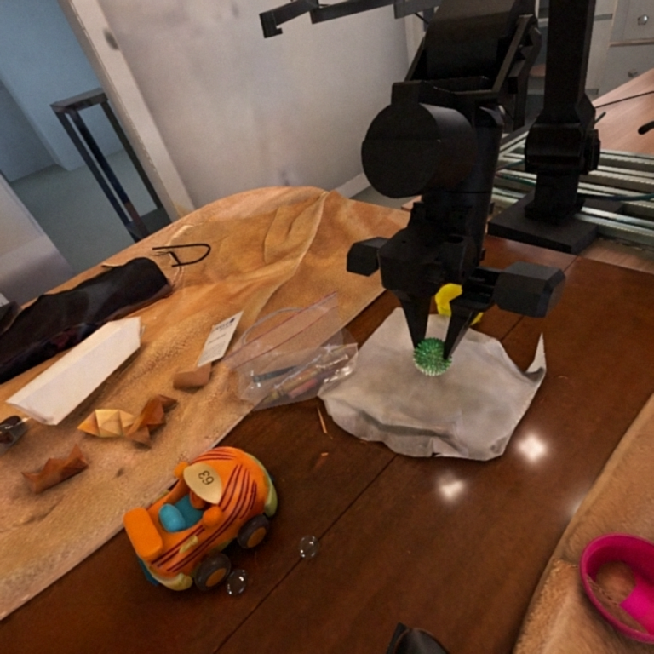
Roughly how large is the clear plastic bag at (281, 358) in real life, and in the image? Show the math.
Actual span ≈ 14.2 cm
Edges: (238, 376), (349, 332)
Span in the image = sqrt((349 - 238)^2 + (376 - 332)^2) = 119 px
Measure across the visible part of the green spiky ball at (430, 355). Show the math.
Actual span ≈ 3.8 cm
Edges: (422, 340), (441, 374)
Span in the image = sqrt((441 - 422)^2 + (374 - 340)^2) = 39 px
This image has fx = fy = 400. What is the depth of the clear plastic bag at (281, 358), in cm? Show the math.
Depth = focal length * actual span / span in the image = 400 * 14.2 / 119 = 47.7 cm
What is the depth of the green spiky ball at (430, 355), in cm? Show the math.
Depth = focal length * actual span / span in the image = 400 * 3.8 / 39 = 39.0 cm
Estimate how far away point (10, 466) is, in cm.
47.9
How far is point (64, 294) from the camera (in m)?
0.652
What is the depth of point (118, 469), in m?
0.442
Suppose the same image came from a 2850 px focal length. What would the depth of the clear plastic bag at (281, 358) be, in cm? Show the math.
Depth = focal length * actual span / span in the image = 2850 * 14.2 / 119 = 340.1 cm
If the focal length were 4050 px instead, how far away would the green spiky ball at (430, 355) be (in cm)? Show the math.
Depth = focal length * actual span / span in the image = 4050 * 3.8 / 39 = 394.6 cm
